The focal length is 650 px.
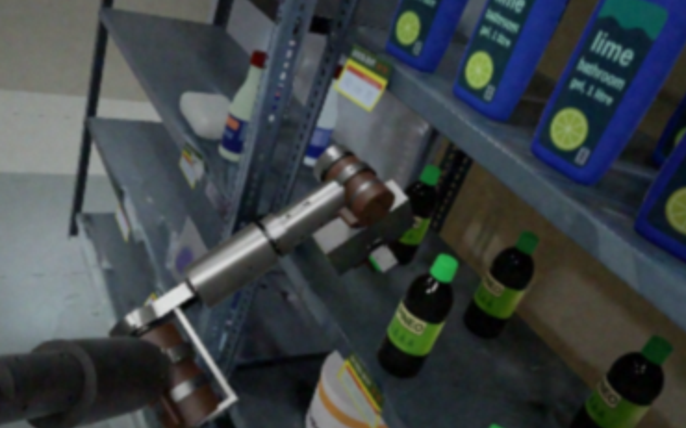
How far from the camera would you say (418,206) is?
1.150 meters

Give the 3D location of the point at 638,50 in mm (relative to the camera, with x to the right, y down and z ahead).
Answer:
(283, -157, 644)

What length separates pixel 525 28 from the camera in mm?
754

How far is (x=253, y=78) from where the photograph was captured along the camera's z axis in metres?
1.286

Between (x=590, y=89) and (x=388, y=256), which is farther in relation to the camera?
(x=388, y=256)

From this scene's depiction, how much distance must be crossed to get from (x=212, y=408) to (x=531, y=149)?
0.448 meters

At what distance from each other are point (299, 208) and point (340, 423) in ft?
1.970

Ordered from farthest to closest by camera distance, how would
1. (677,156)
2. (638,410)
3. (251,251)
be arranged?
(638,410) → (251,251) → (677,156)

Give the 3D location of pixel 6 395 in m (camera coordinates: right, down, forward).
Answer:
(-0.226, 0.122, 0.429)

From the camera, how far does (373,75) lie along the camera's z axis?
90.0 cm

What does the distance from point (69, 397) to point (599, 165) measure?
1.792 feet

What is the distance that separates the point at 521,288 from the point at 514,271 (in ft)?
0.120

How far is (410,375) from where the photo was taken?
942 millimetres

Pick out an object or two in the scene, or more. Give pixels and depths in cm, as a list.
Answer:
- price sign [364, 89]: 90.8 cm
- black bottle [482, 314]: 108.2 cm

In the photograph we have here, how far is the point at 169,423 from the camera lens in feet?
2.245

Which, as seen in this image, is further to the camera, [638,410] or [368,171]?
[638,410]

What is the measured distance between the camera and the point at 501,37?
77.8cm

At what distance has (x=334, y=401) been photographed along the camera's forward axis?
1.215m
